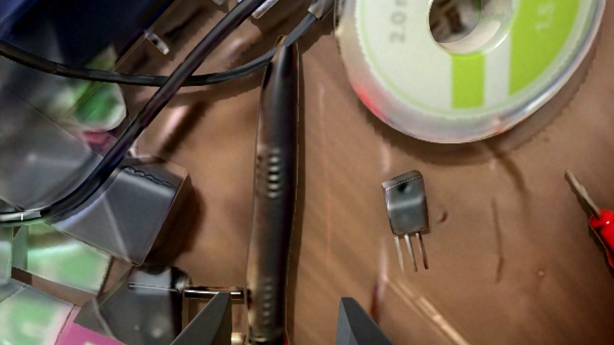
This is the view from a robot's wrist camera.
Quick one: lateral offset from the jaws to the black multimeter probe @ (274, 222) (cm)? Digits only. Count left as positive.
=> 0.3
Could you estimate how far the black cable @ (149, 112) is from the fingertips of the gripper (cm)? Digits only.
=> 5.8
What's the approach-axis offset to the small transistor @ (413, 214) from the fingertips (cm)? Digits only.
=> 3.5
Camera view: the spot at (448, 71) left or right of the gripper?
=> right
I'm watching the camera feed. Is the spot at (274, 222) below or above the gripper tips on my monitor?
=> above
